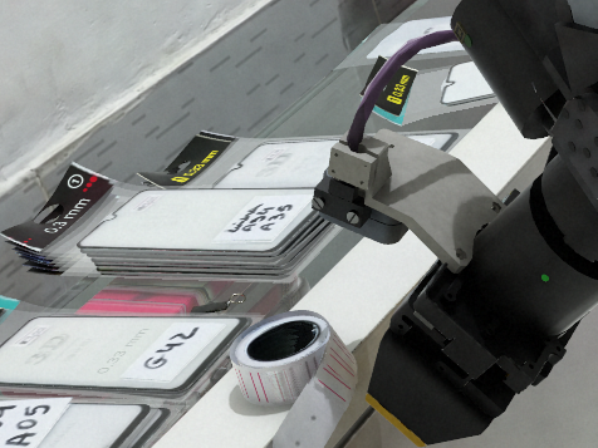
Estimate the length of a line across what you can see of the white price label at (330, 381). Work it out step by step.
Actual size: about 2.1 cm
Edges: (316, 370), (351, 398)
Apparent size = sqrt((351 - 316)^2 + (398 - 370)^2) = 45 px
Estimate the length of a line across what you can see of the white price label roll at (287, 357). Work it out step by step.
Actual size: about 6.2 cm
Edges: (228, 354), (356, 362)
Apparent size = sqrt((356 - 228)^2 + (362 - 354)^2) = 128 px
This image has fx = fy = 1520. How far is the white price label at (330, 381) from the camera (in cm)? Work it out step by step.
Depth = focal length * actual size / apparent size = 1520 * 2.1 / 45 = 70.9 cm
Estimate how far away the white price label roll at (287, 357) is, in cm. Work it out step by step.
Depth = focal length * actual size / apparent size = 1520 * 6.2 / 128 = 73.6 cm
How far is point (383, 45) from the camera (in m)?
1.173
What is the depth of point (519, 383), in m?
0.644
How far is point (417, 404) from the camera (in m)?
0.676
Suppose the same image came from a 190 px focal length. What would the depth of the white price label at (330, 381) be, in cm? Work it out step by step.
Depth = focal length * actual size / apparent size = 190 * 2.1 / 45 = 8.9 cm
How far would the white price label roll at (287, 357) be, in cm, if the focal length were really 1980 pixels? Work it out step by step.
Depth = focal length * actual size / apparent size = 1980 * 6.2 / 128 = 95.9 cm
